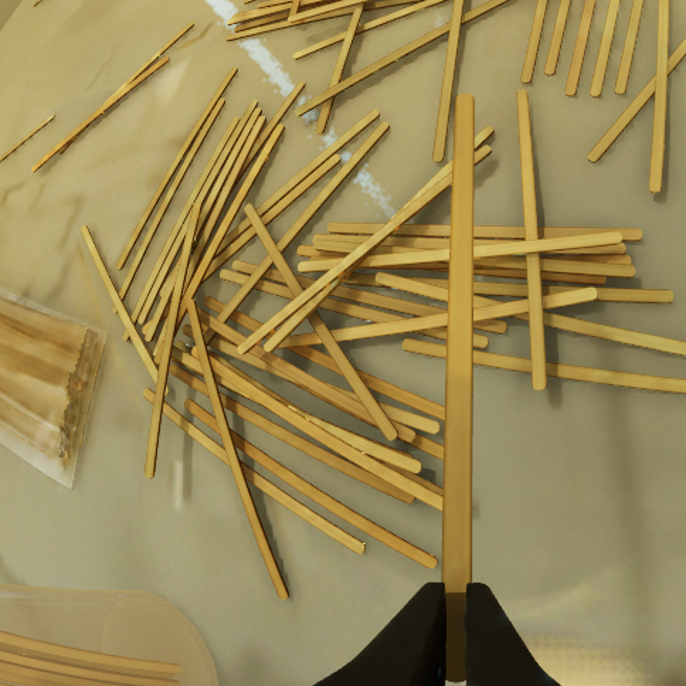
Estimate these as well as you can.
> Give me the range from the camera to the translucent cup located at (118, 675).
about 18.7 cm
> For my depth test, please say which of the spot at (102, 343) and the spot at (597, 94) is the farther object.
the spot at (102, 343)
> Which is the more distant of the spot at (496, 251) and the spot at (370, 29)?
the spot at (370, 29)
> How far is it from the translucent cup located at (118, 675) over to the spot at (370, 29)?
about 31.4 cm
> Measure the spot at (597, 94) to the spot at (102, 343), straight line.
about 27.4 cm
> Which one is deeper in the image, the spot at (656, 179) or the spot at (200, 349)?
the spot at (200, 349)
